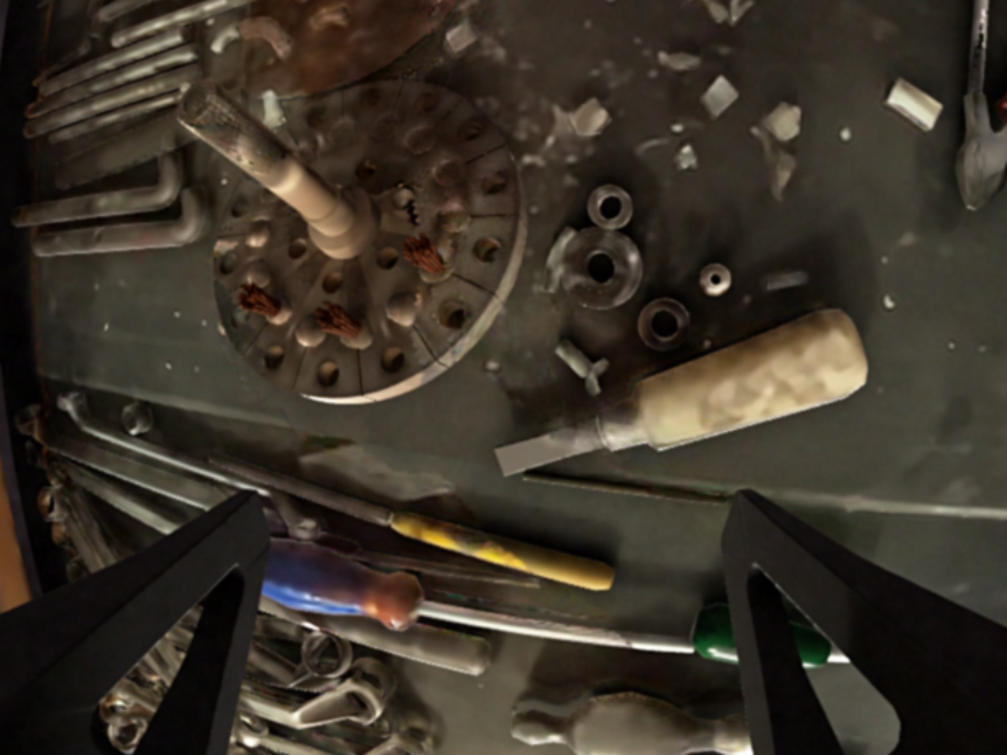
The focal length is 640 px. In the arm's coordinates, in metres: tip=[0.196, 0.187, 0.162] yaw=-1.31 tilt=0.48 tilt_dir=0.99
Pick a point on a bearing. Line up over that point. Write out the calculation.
Bearing: at (582, 248)
Spot straight below the gripper: (613, 384)
Error right in the image: about -0.013 m
Error up in the image: about 0.051 m
Image right, in the arm's axes = (cos(yaw), sin(yaw)) = (cos(-1.31), sin(-1.31)) = (0.258, -0.966)
Image up, in the arm's axes = (-sin(yaw), cos(yaw)) = (0.966, 0.258)
Move = error right * image right + error up * image up = -0.013 * (0.258, -0.966) + 0.051 * (0.966, 0.258) = (0.046, 0.026) m
Goal = tip + move = (0.196, 0.187) + (0.046, 0.026) = (0.242, 0.213) m
Length of the move = sqrt(0.046^2 + 0.026^2) = 0.053 m
Lined up before the move (within 0.02 m)? 0.053 >= 0.02, so no
